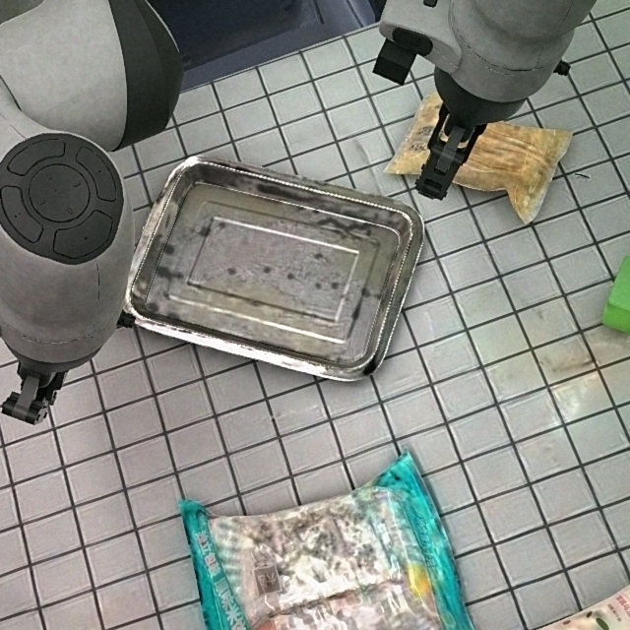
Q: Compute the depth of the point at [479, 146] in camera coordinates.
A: 46.5 inches
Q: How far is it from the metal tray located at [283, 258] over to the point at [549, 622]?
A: 15.9 inches
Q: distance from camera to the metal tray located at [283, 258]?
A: 46.6 inches
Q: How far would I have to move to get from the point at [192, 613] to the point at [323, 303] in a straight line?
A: 11.8 inches
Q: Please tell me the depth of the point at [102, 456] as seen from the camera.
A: 44.4 inches
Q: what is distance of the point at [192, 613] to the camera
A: 41.9 inches
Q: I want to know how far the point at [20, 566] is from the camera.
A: 43.1 inches
